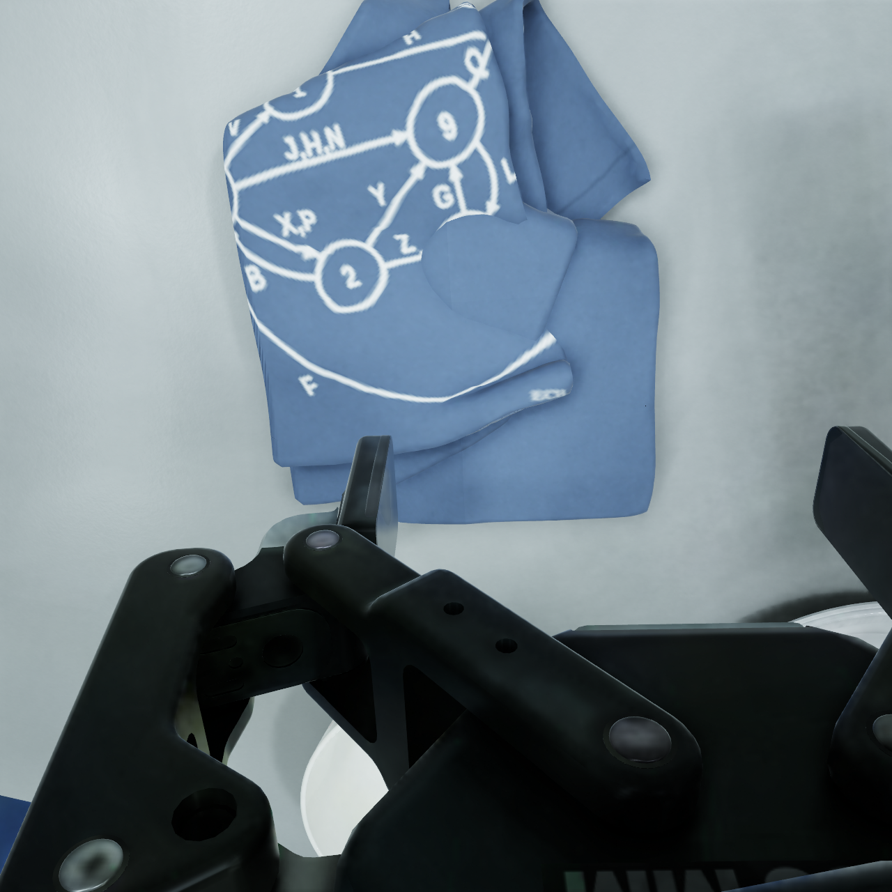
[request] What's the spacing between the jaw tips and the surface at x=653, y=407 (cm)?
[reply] 19.4
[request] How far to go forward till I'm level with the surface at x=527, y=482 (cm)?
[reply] 17.2
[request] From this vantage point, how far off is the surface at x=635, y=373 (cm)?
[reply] 34.9
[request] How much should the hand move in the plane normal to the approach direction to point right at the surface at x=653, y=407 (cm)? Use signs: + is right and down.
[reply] (5.8, 6.3)
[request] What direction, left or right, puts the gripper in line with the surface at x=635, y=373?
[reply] right
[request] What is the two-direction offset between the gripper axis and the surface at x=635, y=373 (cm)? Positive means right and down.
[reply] (4.8, 4.6)
